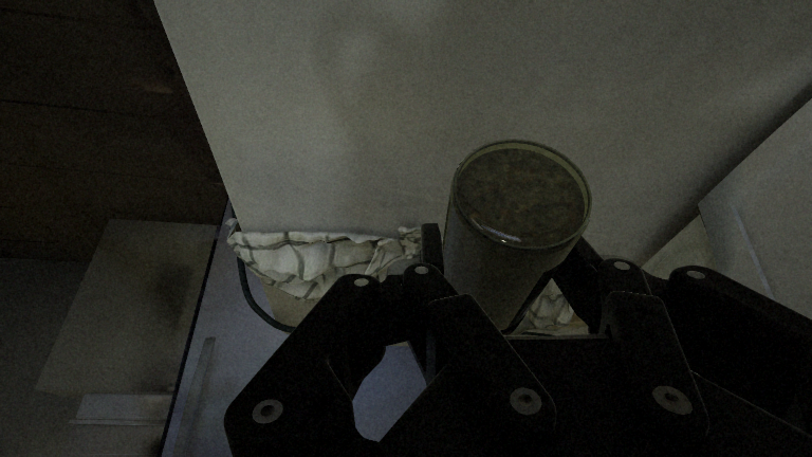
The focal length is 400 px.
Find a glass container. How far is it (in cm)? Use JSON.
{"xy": [501, 193], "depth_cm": 12.1}
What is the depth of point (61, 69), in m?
1.089
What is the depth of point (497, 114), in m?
0.220
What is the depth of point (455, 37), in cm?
18.1
